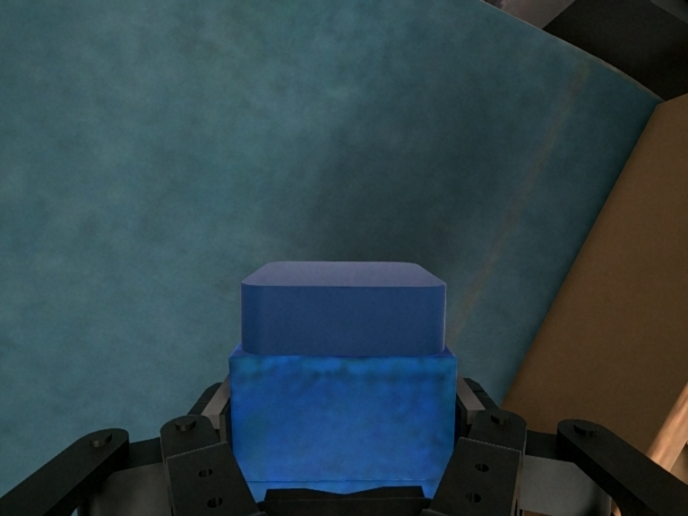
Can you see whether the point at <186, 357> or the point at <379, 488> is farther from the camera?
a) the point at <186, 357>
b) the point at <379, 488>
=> a
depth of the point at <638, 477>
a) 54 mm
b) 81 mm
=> b
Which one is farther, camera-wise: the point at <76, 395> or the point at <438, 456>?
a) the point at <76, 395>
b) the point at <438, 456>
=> a
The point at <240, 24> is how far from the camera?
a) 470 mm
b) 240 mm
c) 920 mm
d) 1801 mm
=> b
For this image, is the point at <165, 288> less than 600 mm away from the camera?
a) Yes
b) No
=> a
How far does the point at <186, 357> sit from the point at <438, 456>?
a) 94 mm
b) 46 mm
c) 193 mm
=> c
